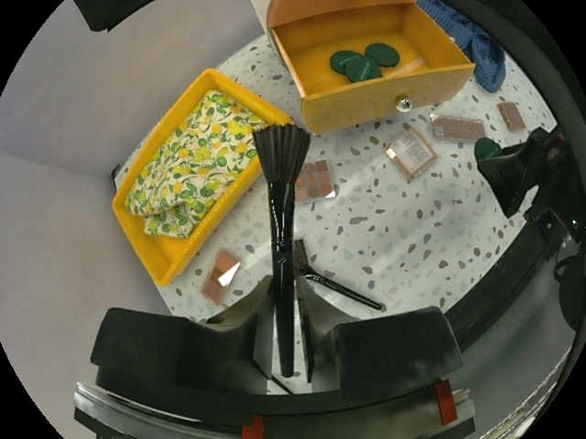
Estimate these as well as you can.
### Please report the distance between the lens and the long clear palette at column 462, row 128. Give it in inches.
roughly 11.5 in

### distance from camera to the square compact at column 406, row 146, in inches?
roughly 12.4 in

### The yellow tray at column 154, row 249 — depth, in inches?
roughly 15.4 in

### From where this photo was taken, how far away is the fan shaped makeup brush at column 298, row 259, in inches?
roughly 13.6 in

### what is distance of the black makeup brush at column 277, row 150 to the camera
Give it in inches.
roughly 5.1 in

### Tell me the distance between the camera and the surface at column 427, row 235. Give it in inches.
roughly 12.4 in

